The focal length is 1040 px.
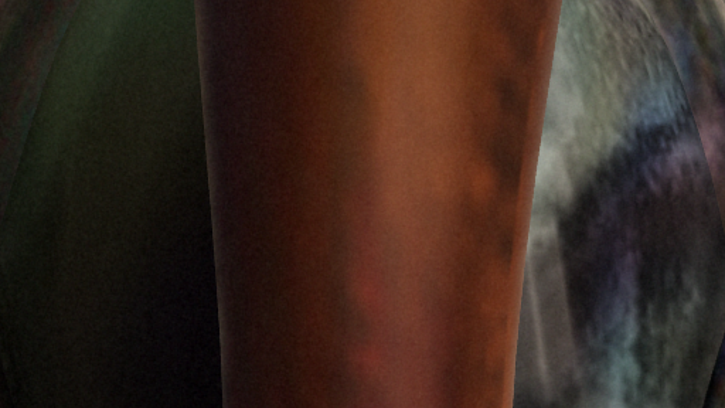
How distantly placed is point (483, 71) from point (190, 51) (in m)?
0.093

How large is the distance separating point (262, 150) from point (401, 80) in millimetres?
12

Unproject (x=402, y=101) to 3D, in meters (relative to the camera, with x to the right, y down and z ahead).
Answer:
(0.003, -0.008, 0.078)

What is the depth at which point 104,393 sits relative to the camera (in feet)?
0.552

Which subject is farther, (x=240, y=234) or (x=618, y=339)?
(x=618, y=339)

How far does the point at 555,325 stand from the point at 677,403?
29 millimetres

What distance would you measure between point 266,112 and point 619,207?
102 mm

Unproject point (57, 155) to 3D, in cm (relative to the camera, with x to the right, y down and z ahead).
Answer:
(-5.2, -0.8, 17.7)

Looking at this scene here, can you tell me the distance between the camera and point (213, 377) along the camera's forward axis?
0.535 ft

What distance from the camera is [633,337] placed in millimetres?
170

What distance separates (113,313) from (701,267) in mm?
99

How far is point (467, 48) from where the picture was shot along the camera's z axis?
0.260 feet

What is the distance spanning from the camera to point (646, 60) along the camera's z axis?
0.178m

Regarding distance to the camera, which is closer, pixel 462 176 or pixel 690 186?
pixel 462 176

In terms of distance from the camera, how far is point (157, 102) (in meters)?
0.167

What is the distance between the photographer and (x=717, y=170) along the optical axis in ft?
0.609

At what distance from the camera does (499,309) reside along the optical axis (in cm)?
8.5

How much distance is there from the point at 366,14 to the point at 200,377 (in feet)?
0.325

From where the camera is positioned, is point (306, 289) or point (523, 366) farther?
point (523, 366)

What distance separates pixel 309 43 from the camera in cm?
7.7

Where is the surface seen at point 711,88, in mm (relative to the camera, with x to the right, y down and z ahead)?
(61, -20, 184)
